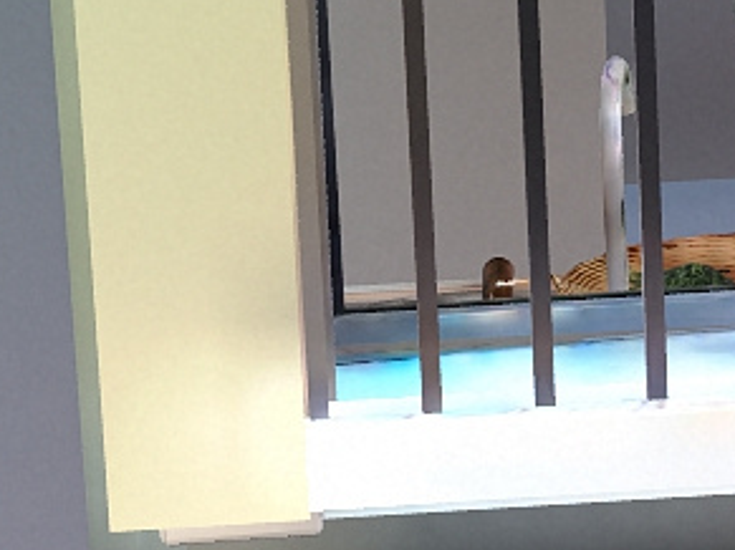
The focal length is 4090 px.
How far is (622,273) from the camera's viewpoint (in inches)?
169.44

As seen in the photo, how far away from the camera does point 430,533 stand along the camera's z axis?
4.016m

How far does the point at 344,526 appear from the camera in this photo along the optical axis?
4011mm

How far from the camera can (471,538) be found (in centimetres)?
401.9

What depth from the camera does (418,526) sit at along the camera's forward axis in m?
4.014

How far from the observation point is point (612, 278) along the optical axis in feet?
14.126

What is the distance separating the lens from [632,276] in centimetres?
465.4

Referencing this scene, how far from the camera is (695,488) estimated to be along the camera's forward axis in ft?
13.261
